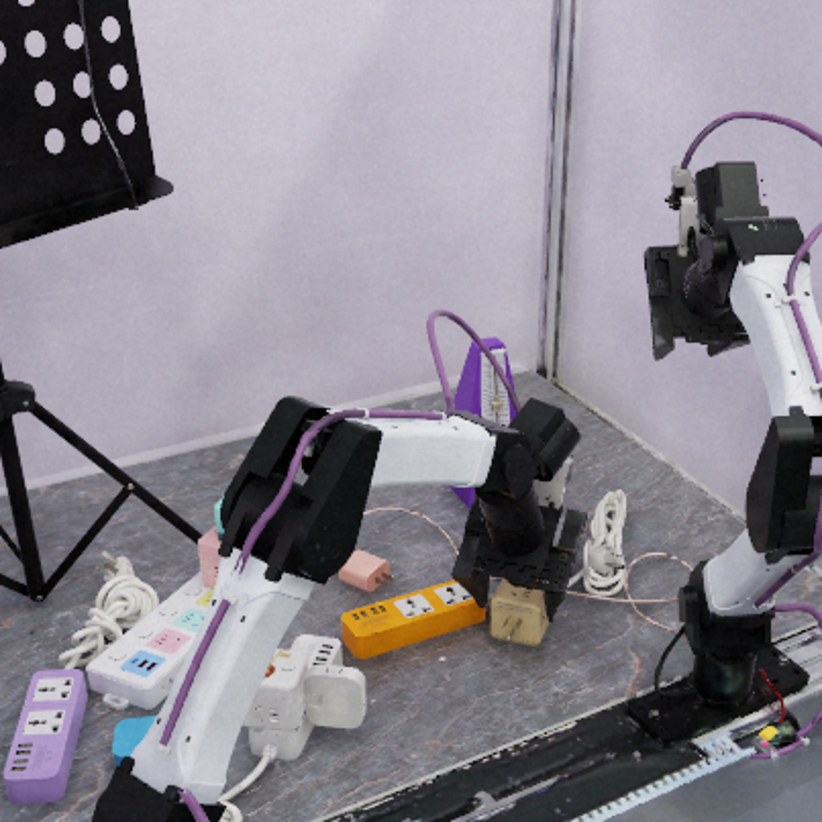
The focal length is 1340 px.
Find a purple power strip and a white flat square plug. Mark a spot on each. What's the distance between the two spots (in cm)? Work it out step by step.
Purple power strip: at (33, 782), depth ≈ 122.2 cm
White flat square plug: at (333, 690), depth ≈ 129.0 cm
Difference in the image plane ≈ 27.1 cm
Depth difference = 129.0 − 122.2 = 6.8 cm
Distance = √(difference in the image plane² + depth difference²) = √(27.1² + 6.8²) = 27.9 cm
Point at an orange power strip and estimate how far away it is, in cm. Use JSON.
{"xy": [447, 612], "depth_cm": 146.9}
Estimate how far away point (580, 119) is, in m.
1.859
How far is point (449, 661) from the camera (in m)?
1.442
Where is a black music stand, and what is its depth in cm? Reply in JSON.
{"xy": [1, 196], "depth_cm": 121.5}
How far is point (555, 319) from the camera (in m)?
2.034
